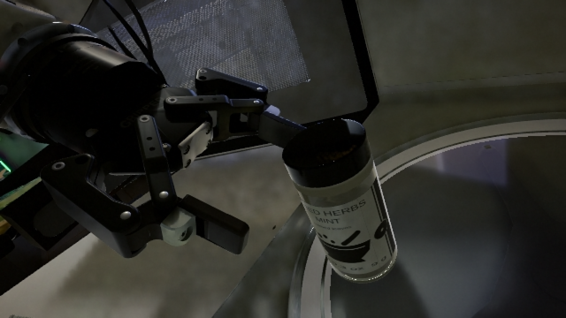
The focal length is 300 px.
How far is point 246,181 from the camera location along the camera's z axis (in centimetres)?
42.5

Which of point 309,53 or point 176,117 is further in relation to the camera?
point 309,53

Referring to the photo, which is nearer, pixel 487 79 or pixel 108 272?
pixel 487 79

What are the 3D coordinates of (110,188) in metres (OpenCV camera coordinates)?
(-0.151, 0.026, 0.263)

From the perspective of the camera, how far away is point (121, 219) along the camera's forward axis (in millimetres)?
136

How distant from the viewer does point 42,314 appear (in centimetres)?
35.3

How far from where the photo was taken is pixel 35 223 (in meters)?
0.213

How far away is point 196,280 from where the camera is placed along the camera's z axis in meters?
0.304

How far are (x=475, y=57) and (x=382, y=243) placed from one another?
8.20 inches

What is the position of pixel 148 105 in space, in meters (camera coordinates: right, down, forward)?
(-0.090, -0.036, 0.200)

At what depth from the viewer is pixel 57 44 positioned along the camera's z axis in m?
0.185

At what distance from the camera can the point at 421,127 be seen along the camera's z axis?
0.282 meters

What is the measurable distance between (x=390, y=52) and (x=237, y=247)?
0.260 m

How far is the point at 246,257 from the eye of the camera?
0.305 metres

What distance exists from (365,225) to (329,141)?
0.155 feet

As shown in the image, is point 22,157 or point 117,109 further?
point 22,157

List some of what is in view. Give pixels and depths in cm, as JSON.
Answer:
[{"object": "small jar", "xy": [372, 251], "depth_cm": 16.3}]
